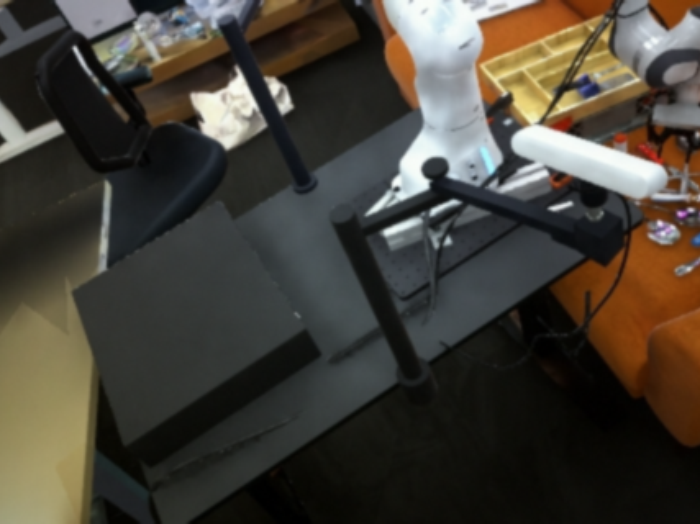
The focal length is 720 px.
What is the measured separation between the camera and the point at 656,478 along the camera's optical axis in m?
1.718

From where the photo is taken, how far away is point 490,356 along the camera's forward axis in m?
2.067

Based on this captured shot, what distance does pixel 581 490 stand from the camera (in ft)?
5.755

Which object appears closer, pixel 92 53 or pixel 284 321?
pixel 284 321

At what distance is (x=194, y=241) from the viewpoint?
148.6 centimetres

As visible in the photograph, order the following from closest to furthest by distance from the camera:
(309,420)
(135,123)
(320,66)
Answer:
(309,420)
(135,123)
(320,66)

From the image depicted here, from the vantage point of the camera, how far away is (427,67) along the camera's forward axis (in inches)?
45.03

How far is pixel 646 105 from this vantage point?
184.3cm

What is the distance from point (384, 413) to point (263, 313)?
862 mm

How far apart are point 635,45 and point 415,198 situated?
72.6 centimetres

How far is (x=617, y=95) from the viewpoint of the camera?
176.7cm

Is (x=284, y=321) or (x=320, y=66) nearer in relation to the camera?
(x=284, y=321)

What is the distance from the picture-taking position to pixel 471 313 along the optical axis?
127.5 centimetres

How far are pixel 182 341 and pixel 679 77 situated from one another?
41.73 inches

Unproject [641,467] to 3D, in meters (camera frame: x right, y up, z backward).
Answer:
(0.709, -0.500, -1.745)

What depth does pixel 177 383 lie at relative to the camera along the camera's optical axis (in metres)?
1.257

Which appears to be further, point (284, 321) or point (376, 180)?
point (376, 180)

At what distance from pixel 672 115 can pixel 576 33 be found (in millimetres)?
625

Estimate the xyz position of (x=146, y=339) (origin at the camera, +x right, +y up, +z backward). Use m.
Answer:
(-0.377, -0.145, -1.348)

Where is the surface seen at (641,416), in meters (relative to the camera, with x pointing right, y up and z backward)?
(0.741, -0.393, -1.824)

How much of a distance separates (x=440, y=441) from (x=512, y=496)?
24.4cm

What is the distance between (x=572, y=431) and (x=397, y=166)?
845mm

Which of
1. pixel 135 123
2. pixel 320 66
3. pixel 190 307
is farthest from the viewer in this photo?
pixel 320 66
